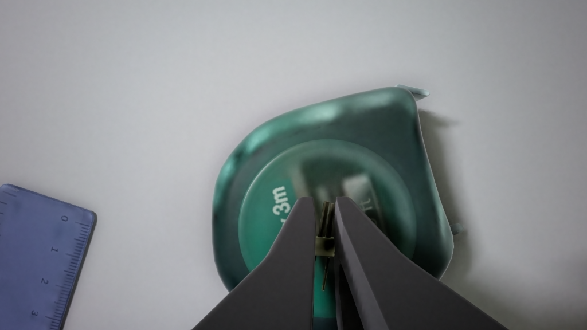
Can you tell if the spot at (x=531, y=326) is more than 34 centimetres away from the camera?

No.

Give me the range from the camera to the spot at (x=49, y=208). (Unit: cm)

Approximately 16.6 centimetres.

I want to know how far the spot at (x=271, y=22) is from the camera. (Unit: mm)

Approximately 167 millimetres.

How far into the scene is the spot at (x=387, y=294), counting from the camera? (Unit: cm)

Approximately 7.1 centimetres.

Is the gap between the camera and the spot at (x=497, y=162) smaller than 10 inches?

Yes.

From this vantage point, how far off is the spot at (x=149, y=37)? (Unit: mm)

Approximately 167 millimetres.

